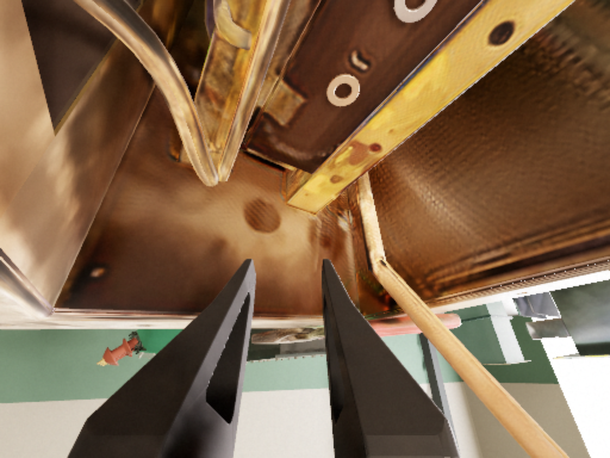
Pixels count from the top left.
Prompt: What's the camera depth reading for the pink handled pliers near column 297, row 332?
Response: Looks like 27.9 centimeters.

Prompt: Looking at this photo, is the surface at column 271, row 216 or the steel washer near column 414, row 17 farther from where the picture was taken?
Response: The farther one is the surface at column 271, row 216.

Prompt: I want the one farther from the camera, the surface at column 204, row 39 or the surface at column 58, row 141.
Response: Looks like the surface at column 204, row 39.

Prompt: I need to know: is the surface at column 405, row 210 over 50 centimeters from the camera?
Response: nope

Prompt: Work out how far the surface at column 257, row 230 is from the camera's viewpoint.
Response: 27.8 centimeters from the camera.

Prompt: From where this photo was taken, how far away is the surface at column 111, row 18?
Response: About 10.1 centimeters from the camera.

